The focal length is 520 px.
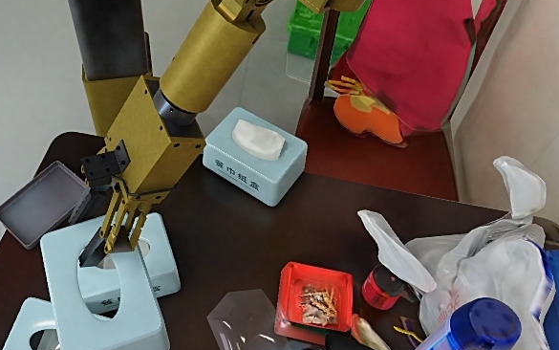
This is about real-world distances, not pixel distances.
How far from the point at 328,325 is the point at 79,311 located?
16.17 inches

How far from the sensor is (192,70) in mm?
405

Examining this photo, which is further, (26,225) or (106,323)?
(26,225)

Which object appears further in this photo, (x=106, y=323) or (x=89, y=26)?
(x=89, y=26)

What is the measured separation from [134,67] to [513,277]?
77.1 centimetres

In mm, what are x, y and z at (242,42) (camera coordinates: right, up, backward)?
(-29, 101, -390)

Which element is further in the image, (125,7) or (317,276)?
(125,7)

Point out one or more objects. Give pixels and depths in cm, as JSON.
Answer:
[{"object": "light blue tissue box", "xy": [145, 338], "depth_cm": 52.8}, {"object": "dark grey tray", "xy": [37, 206], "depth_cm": 87.7}]

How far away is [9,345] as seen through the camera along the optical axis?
26.49 inches

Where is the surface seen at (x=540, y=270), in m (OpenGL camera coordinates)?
(0.307, -0.112, -0.746)

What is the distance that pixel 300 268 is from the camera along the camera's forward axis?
847mm

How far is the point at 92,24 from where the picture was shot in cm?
95.9

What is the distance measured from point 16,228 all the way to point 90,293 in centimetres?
23.2

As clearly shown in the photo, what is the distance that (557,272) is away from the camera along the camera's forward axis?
2.656 feet

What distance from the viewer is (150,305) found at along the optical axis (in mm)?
543

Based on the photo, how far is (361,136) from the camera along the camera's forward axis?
1.54 m

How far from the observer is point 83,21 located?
947 millimetres

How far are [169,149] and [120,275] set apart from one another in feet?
0.65
